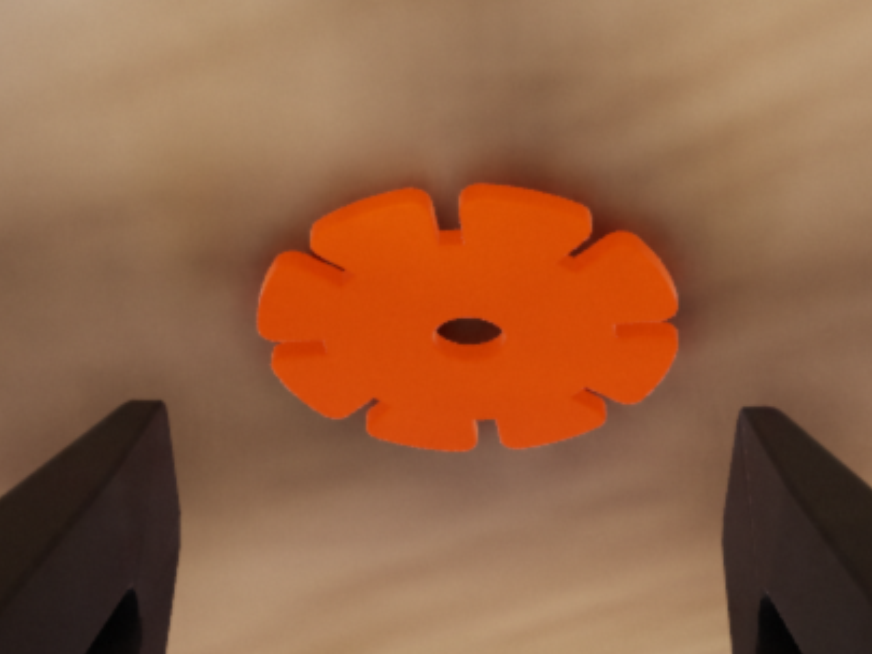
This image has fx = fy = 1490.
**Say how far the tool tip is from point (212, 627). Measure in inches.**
Approx. 2.3 in.

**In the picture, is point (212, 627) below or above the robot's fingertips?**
Below.

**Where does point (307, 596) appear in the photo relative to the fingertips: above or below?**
Below.

